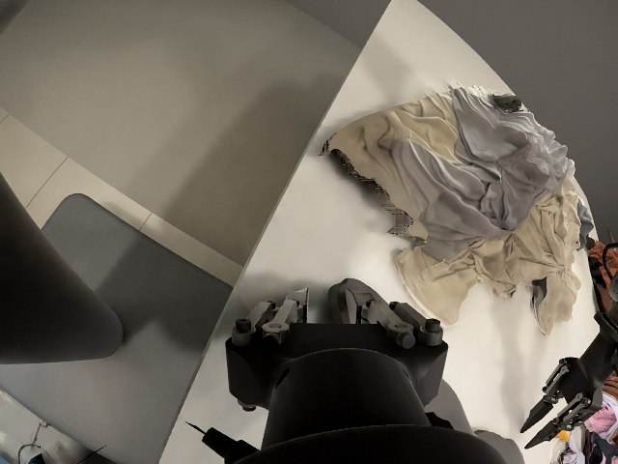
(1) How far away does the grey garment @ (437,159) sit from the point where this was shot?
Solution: Roughly 0.330 m from the viewpoint.
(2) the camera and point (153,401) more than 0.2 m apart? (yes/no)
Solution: yes
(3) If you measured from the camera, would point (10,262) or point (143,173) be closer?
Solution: Looks like point (10,262).
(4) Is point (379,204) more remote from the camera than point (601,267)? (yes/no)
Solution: no
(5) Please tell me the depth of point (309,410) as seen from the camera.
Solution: That's 0.063 m.
